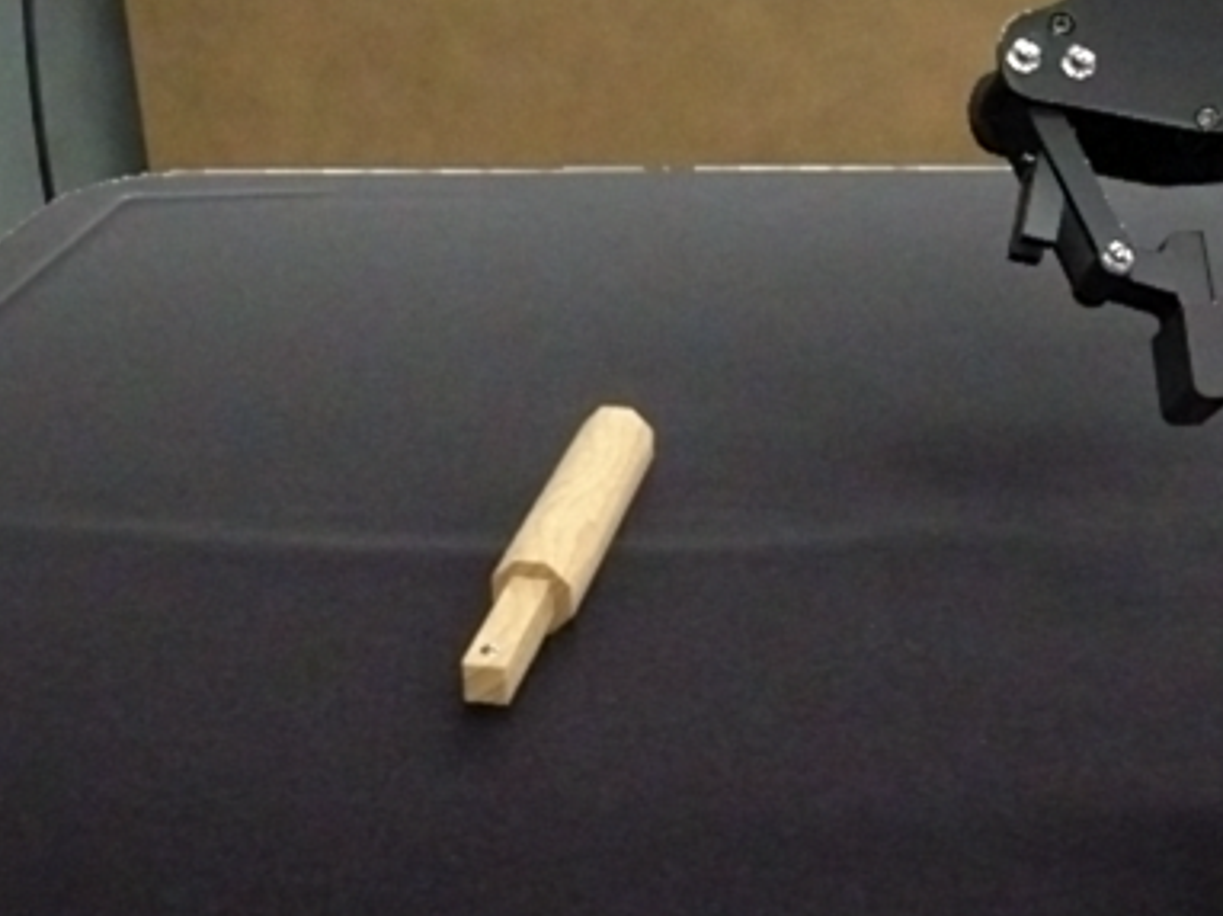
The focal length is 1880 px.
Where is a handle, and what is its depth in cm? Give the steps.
Position in the image: (529, 610)
Edges: (516, 539), (591, 577)
Size in the image = √((591 - 516)² + (577 - 539)²) = 84 px
Real size ≈ 2.0 cm
Depth = focal length · real size / size in the image = 1880 · 2.0 / 84 = 44.8 cm
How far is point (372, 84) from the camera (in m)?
1.427
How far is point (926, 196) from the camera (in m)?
0.723
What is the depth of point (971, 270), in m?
0.644
